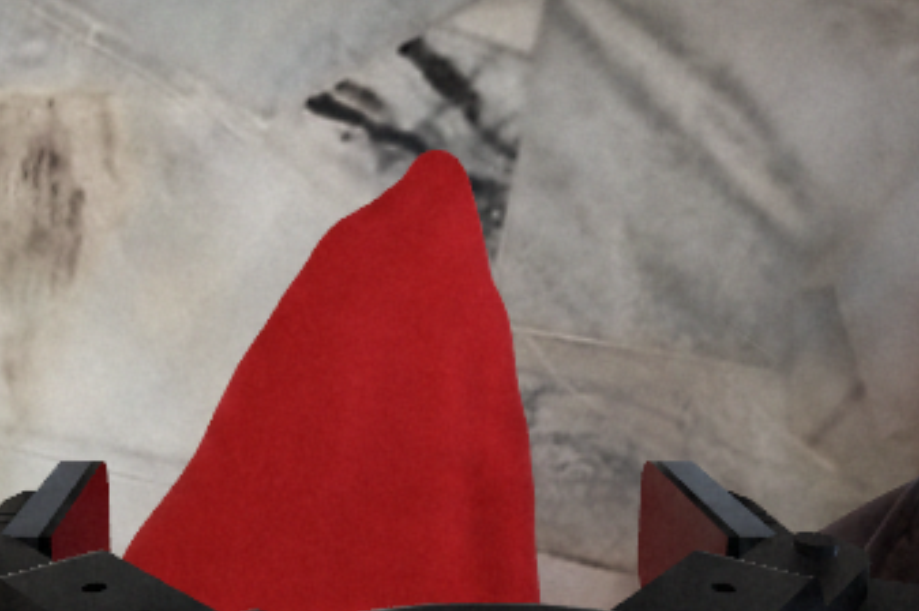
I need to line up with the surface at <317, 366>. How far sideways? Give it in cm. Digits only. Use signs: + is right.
-0.9

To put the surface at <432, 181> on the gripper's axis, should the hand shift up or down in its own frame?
up

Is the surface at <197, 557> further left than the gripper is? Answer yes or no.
yes

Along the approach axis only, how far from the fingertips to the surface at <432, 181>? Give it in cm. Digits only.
6.4

